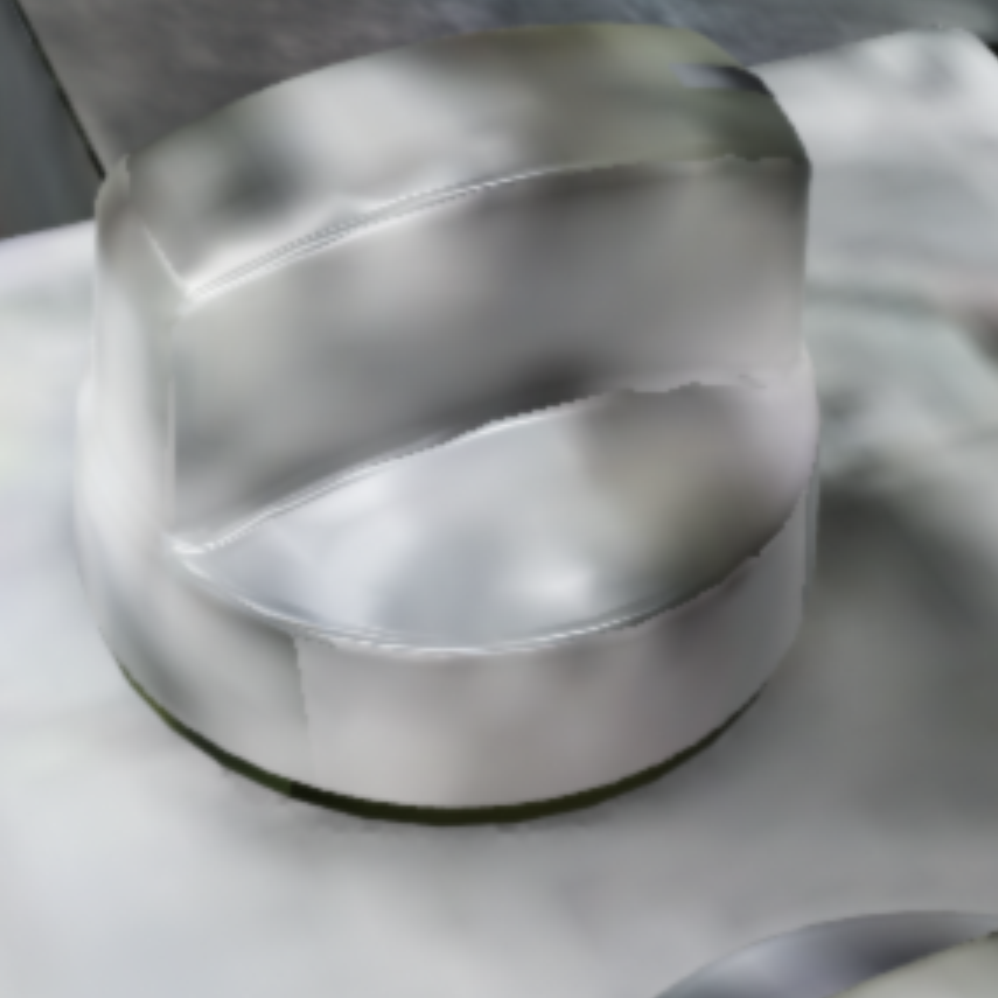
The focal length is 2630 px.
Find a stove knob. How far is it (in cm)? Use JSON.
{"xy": [365, 442], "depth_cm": 15.8}
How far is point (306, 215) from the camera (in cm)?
14.9
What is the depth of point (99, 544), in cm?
16.6
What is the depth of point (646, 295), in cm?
15.9
